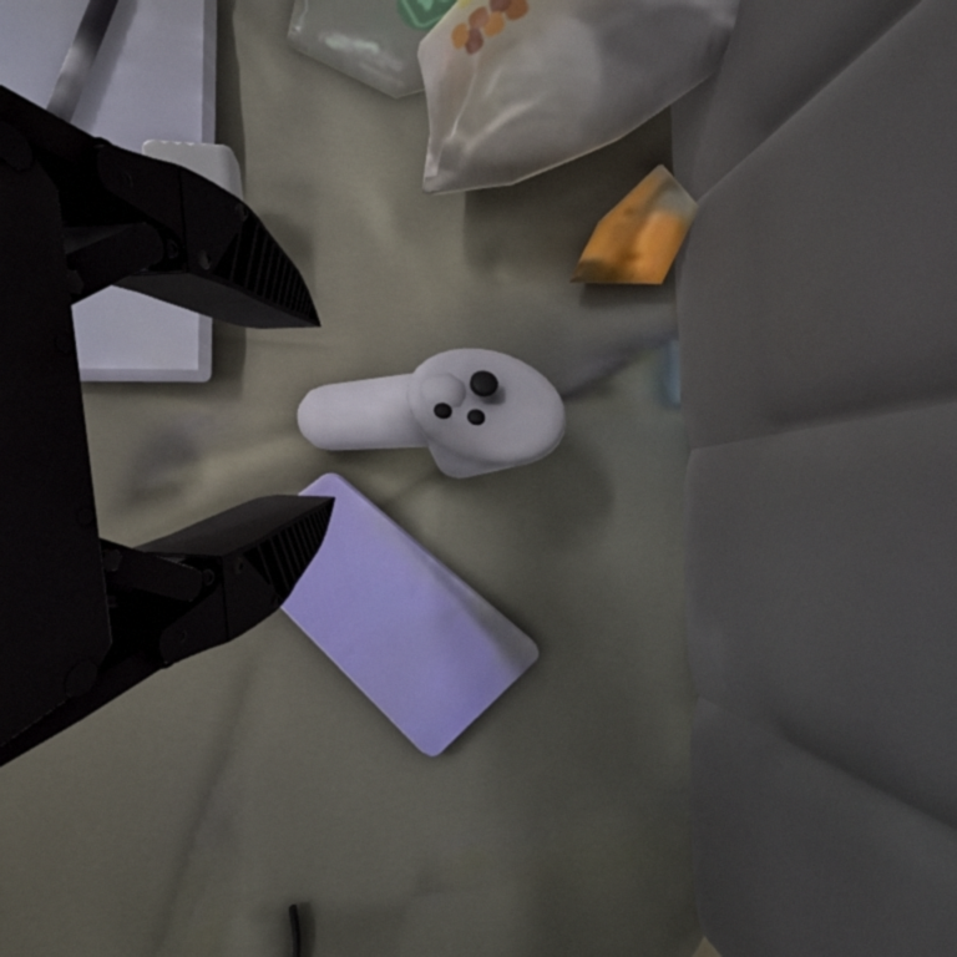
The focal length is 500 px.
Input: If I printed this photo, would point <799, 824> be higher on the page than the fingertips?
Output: No.
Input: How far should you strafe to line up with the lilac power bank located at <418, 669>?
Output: 2.1 centimeters right.
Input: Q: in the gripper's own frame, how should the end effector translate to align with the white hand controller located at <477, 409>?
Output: 5.5 centimeters right; 0.1 centimeters up.
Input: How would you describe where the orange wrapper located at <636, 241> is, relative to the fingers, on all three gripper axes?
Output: 13.4 centimeters right; 9.9 centimeters up; 15.8 centimeters forward.
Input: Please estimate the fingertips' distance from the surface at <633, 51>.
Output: 25.6 centimeters.
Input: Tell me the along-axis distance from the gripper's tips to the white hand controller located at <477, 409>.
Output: 5.7 centimeters.
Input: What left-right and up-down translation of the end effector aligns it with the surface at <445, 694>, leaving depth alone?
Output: 3.5 centimeters right; 15.2 centimeters down.
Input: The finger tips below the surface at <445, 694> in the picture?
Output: No.
